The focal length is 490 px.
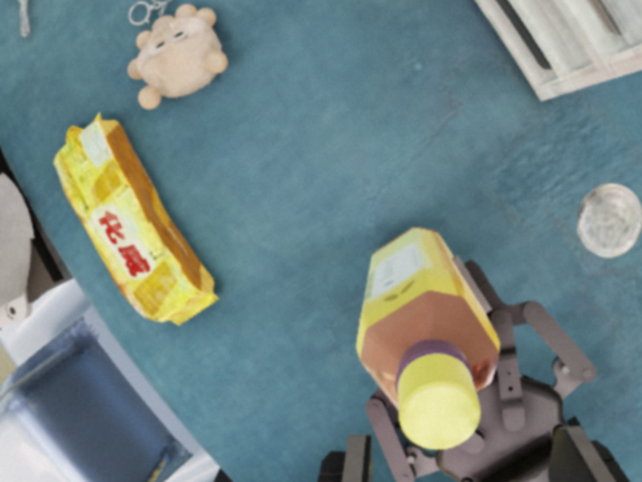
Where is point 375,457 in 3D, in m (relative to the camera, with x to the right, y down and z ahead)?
(0.048, 0.206, 0.433)

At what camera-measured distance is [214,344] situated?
0.429 meters

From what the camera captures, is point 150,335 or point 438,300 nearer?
point 438,300

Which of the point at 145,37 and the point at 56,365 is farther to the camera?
the point at 56,365

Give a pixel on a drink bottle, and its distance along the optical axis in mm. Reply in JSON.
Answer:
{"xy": [438, 302], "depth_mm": 205}

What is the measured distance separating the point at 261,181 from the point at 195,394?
0.210 m

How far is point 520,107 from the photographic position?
0.357 metres

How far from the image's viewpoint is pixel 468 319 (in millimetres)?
204

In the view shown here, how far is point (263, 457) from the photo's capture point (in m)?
0.448

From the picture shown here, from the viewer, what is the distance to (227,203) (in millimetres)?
402

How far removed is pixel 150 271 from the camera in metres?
0.377

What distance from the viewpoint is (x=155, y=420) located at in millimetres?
624

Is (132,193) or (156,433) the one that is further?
(156,433)

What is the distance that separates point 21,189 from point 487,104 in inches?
17.32

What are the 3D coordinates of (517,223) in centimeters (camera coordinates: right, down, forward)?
(15.9, -1.5, 37.5)

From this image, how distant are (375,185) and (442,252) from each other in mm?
120

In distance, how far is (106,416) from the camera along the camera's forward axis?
0.552 meters

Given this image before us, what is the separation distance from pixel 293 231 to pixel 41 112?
274 mm

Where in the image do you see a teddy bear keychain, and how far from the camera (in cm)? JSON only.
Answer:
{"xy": [166, 56], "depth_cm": 32.6}

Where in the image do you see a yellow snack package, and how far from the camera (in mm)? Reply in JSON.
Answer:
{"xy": [115, 170], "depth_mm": 365}
